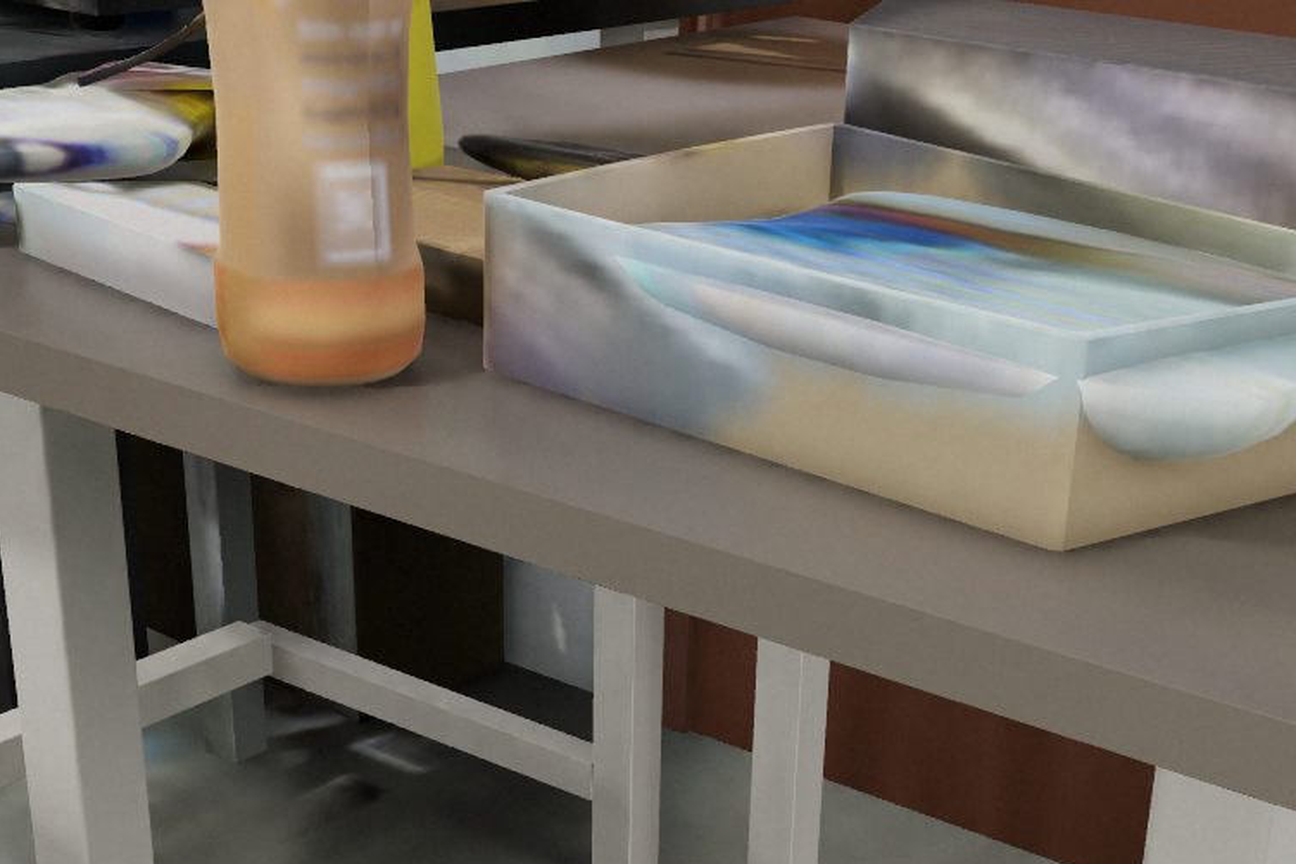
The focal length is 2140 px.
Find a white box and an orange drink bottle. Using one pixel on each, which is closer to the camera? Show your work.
White box: at (121, 230), depth ≈ 74.6 cm
Orange drink bottle: at (335, 238), depth ≈ 65.2 cm
Comparison: 65.2 < 74.6
Answer: orange drink bottle
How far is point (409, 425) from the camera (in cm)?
64.7
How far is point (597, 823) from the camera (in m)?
1.715
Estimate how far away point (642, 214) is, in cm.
73.0
